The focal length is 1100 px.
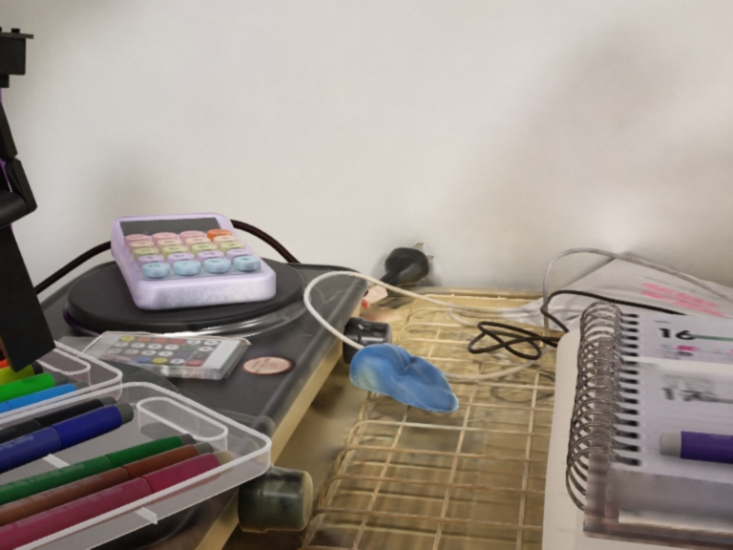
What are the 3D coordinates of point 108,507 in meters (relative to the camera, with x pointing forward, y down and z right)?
(0.414, 0.087, -0.097)

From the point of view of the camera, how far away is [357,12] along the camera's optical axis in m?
0.882

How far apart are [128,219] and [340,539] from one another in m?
0.344

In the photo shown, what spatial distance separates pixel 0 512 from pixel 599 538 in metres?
0.220

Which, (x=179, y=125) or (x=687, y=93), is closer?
(x=687, y=93)

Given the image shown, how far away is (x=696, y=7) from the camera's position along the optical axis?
83.5 cm

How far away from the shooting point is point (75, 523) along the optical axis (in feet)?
1.328

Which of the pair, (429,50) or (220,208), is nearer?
(429,50)

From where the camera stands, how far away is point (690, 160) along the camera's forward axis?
866 mm

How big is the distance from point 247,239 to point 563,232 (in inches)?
10.54

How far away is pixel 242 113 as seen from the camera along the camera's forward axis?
3.022 feet

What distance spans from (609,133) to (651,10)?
0.320 feet

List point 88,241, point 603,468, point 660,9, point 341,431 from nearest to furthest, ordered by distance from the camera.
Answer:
point 603,468 → point 341,431 → point 660,9 → point 88,241

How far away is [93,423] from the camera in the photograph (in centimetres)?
48.6

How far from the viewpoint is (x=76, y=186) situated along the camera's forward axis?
3.170ft

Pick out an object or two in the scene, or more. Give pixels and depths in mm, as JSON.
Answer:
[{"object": "lavender calculator", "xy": [142, 246], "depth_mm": 722}, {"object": "wire rack", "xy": [322, 502], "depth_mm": 557}, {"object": "white cable", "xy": [530, 311], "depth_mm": 789}, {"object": "white spiral notebook", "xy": [682, 508], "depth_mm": 398}]

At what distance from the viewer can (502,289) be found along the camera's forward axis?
906mm

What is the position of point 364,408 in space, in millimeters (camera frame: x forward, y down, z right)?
(653, 79, -1)
